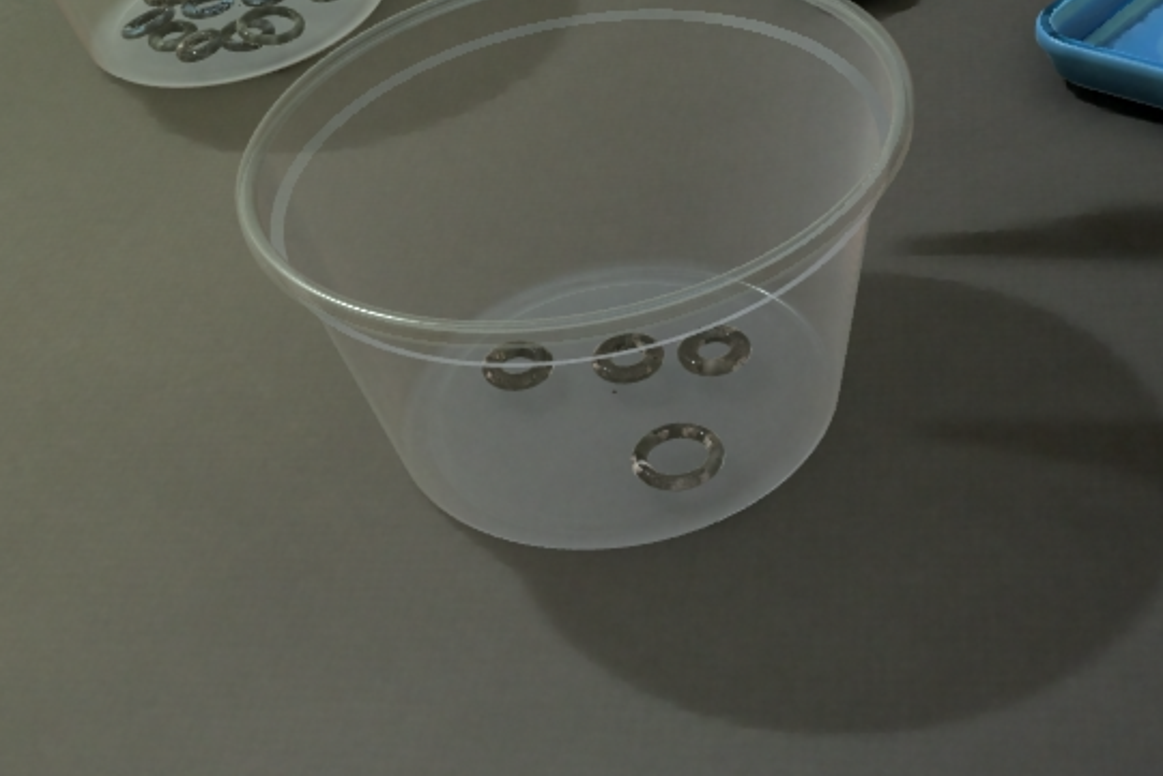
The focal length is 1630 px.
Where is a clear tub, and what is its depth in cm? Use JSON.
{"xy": [517, 293], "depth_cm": 35.4}
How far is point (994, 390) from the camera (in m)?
0.31
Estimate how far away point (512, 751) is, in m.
0.27
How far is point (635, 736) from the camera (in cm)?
26.5
